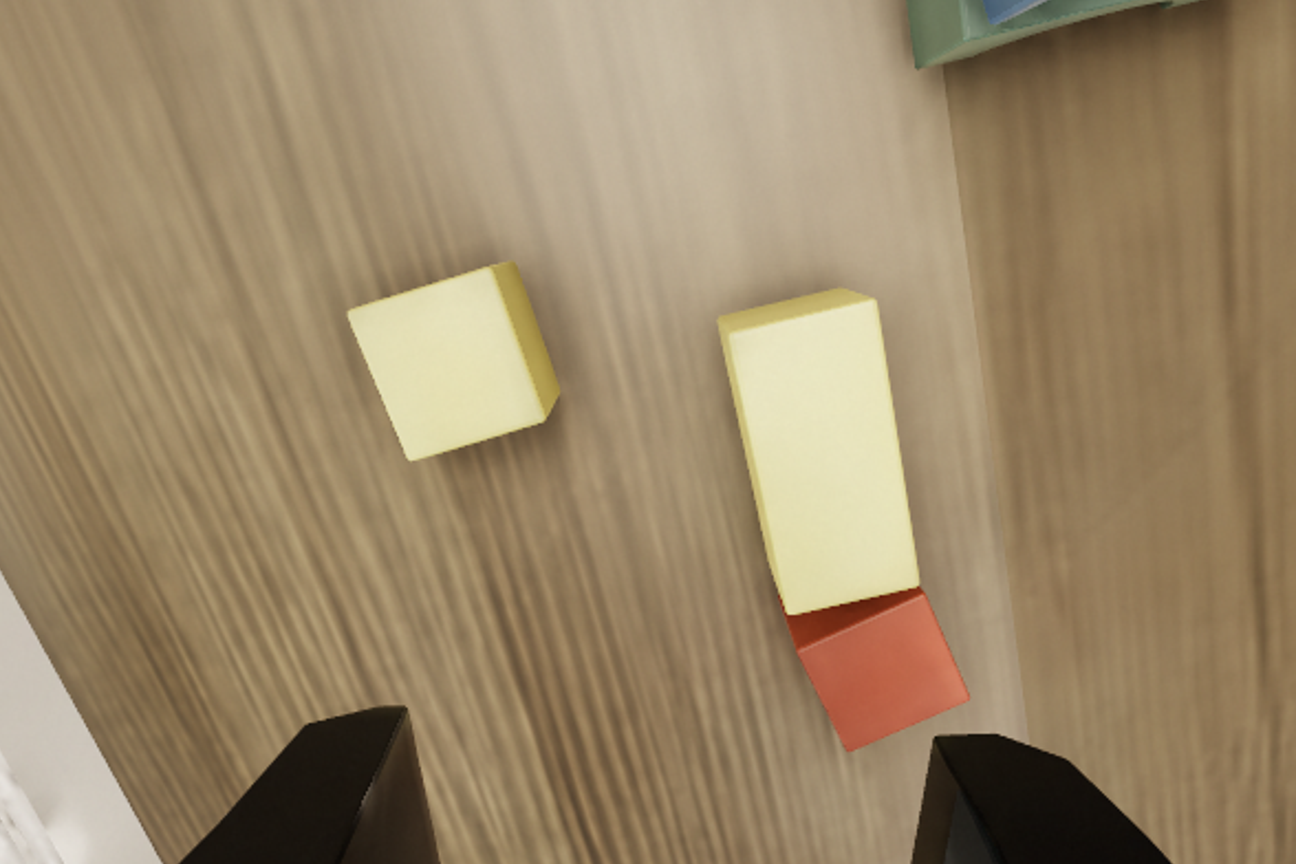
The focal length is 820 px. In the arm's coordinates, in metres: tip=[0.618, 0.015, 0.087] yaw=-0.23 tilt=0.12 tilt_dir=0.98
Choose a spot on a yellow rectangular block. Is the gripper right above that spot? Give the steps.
Yellow rectangular block: pixel (807, 371)
Going straight down, the gripper lands at: (665, 494)
Offset right in the picture ≈ 0.026 m
Offset up in the picture ≈ 0.033 m
Picture right, in the arm's axes = (cos(yaw), sin(yaw)) = (cos(-0.23), sin(-0.23)) = (0.974, -0.228)
Picture up, in the arm's axes = (-sin(yaw), cos(yaw)) = (0.228, 0.974)
Move = offset right * picture right + offset up * picture up = 0.026 * (0.974, -0.228) + 0.033 * (0.228, 0.974) = (0.033, 0.026) m
New position = tip + move = (0.618, 0.015) + (0.033, 0.026) = (0.651, 0.041) m
Length of the move = sqrt(0.033^2 + 0.026^2) = 0.042 m
Lined up (within 0.02 m)? 0.042 >= 0.02, so no
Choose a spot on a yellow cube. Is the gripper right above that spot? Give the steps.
Yellow cube: pixel (450, 331)
Going straight down, the gripper lands at: (665, 494)
Offset right in the picture ≈ -0.038 m
Offset up in the picture ≈ 0.040 m
Picture right, in the arm's axes = (cos(yaw), sin(yaw)) = (cos(-0.23), sin(-0.23)) = (0.974, -0.228)
Picture up, in the arm's axes = (-sin(yaw), cos(yaw)) = (0.228, 0.974)
Move = offset right * picture right + offset up * picture up = -0.038 * (0.974, -0.228) + 0.040 * (0.228, 0.974) = (-0.028, 0.048) m
New position = tip + move = (0.618, 0.015) + (-0.028, 0.048) = (0.590, 0.063) m
Length of the move = sqrt((-0.028)^2 + 0.048^2) = 0.056 m
Lined up (within 0.02 m)? 0.056 >= 0.02, so no
